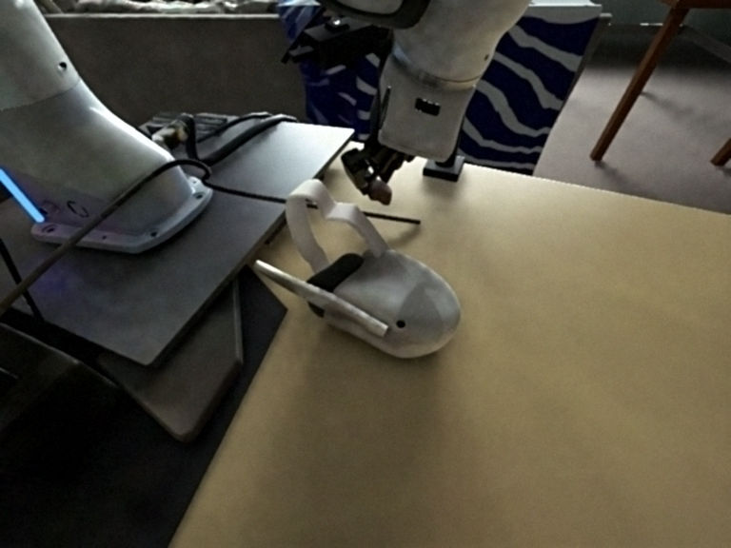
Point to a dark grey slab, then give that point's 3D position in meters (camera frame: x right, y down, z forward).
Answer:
(217, 332), at (-0.153, 0.060, 0.339)

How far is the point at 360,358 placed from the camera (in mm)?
341

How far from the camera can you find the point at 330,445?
11.35 inches

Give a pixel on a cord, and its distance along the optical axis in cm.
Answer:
[78,237], 31.9 cm

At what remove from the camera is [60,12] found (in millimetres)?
1204

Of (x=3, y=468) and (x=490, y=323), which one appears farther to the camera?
(x=490, y=323)

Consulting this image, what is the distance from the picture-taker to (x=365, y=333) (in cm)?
32.0

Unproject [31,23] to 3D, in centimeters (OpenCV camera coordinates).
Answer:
(-31.6, -23.8, 31.1)

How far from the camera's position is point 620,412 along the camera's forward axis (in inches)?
11.95

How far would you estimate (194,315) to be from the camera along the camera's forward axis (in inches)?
13.36

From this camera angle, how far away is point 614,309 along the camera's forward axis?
0.376 m

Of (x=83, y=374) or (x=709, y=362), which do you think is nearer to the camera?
(x=83, y=374)

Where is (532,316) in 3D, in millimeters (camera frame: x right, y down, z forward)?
(189, 48, 372)

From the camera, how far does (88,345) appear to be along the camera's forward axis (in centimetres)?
35.1

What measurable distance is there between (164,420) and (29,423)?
0.086 meters

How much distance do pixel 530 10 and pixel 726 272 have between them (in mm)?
972

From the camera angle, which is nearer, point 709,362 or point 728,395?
point 728,395

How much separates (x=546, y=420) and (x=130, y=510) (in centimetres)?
35.7

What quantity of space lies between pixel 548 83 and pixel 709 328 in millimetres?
1069
